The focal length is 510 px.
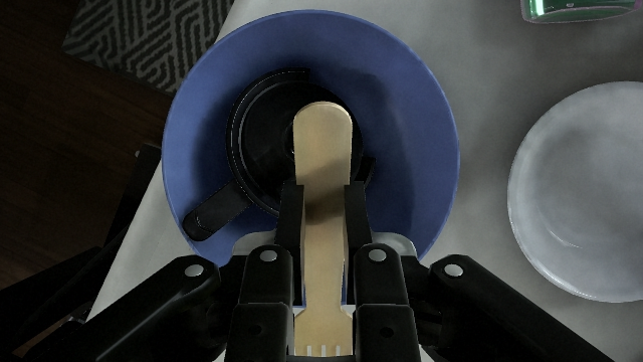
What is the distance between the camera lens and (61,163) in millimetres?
1291

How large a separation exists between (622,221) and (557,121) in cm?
9.0

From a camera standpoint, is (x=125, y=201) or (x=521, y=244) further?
(x=125, y=201)

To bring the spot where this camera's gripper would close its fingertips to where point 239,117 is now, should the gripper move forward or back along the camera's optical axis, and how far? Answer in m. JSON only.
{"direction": "forward", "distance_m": 0.139}

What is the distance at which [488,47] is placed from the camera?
0.346 m

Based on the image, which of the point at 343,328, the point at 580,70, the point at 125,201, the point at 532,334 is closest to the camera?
the point at 532,334

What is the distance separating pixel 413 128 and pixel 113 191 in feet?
3.685

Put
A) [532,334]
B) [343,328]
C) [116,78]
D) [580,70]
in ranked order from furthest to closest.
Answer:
1. [116,78]
2. [580,70]
3. [343,328]
4. [532,334]

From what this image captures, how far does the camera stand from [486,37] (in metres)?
0.346

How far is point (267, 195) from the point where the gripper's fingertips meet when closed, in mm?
143

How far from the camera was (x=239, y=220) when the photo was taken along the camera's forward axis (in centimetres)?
35.0

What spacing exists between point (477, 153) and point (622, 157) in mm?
96

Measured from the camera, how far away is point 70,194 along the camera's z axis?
129.8cm

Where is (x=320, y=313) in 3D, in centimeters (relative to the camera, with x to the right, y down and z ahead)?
(0.0, 5.8, 22.6)

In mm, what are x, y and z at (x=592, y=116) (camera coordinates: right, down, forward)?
(177, -42, 337)

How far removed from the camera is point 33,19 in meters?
1.261

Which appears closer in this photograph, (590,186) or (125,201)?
(590,186)

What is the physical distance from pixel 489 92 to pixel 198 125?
19.5 cm

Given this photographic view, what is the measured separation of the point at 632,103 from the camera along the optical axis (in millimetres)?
325

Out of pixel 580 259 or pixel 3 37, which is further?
pixel 3 37

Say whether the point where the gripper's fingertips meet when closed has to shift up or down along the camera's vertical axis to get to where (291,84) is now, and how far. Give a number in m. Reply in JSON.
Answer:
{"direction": "up", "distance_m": 0.070}

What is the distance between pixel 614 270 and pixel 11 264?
1402mm

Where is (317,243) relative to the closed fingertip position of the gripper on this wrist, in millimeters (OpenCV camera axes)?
(-2, 15, 14)

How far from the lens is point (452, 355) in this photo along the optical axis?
5.21 inches

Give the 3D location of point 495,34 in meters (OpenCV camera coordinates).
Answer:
(0.117, -0.098, 0.345)

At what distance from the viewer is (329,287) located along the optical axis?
211 millimetres

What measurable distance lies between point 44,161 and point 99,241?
0.799 feet
